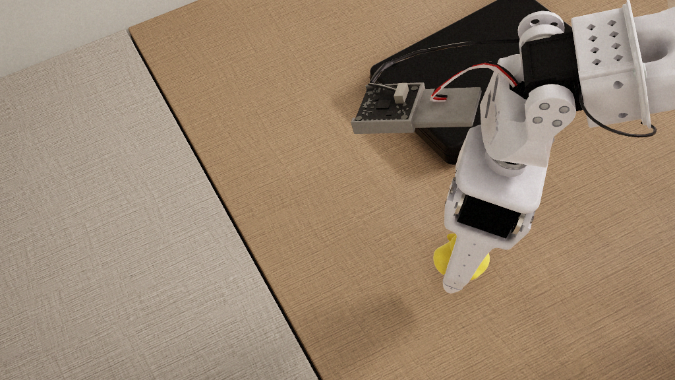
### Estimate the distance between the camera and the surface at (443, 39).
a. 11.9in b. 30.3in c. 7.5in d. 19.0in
b

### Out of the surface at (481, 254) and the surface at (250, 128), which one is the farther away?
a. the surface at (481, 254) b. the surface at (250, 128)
b

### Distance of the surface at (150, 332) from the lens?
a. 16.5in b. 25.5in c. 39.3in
b

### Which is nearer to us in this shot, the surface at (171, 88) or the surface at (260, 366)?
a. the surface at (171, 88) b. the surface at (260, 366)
b

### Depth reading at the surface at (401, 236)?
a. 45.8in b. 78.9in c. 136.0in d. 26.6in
d

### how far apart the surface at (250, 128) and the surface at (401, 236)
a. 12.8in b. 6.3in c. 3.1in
b

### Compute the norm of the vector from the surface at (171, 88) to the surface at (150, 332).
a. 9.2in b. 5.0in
a

